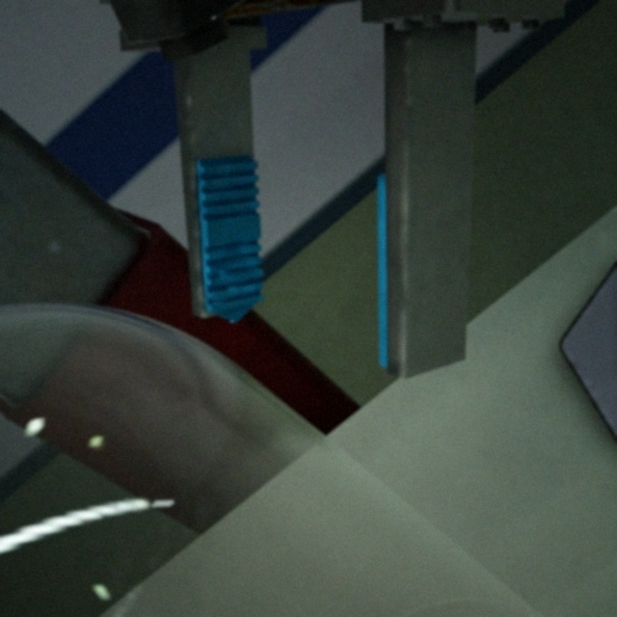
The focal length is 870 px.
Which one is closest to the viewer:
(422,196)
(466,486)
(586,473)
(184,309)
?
(422,196)

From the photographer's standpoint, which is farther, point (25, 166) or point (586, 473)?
point (25, 166)

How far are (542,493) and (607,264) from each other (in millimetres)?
121

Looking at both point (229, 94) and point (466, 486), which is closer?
point (229, 94)

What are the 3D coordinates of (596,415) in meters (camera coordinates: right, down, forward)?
(0.126, 0.047, 0.383)

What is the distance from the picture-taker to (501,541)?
0.38m

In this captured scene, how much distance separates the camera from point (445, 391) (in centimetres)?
44.0

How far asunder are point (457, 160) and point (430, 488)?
0.24m

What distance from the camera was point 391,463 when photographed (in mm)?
435

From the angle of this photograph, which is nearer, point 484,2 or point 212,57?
point 484,2

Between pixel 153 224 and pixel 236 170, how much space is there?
25.6 cm

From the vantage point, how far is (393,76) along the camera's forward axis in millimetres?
191

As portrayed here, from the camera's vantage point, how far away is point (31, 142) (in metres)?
0.45

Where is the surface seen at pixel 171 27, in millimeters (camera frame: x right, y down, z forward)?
(-30, -61, 190)

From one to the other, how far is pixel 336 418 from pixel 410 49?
17.49 inches

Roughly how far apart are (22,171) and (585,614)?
33.5cm

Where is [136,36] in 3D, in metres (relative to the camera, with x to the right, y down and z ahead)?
(-0.040, -0.063, 0.201)

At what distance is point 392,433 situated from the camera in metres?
0.45

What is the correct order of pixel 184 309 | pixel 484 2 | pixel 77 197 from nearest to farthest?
pixel 484 2 → pixel 77 197 → pixel 184 309

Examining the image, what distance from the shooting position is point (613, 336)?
0.39 metres

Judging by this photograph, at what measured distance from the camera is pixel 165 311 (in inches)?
19.96

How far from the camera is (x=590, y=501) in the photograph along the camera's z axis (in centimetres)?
36.2

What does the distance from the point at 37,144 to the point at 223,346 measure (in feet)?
0.54
